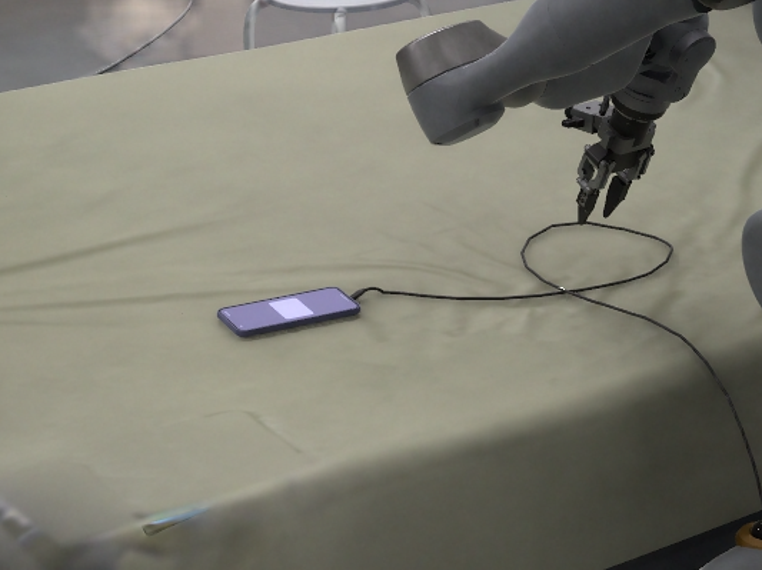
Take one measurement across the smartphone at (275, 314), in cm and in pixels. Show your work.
True size ≈ 16.9 cm
Edge pixels: (225, 324), (352, 299)
Size in the image = √((352 − 225)² + (324 − 299)²) = 129 px
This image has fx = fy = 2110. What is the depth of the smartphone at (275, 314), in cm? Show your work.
Depth = focal length × true size ÷ size in the image = 2110 × 16.9 ÷ 129 = 276.4 cm
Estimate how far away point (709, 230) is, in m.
2.908
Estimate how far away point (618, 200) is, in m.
2.630
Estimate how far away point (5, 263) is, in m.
2.807
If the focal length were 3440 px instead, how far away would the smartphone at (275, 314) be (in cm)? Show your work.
Depth = focal length × true size ÷ size in the image = 3440 × 16.9 ÷ 129 = 450.7 cm
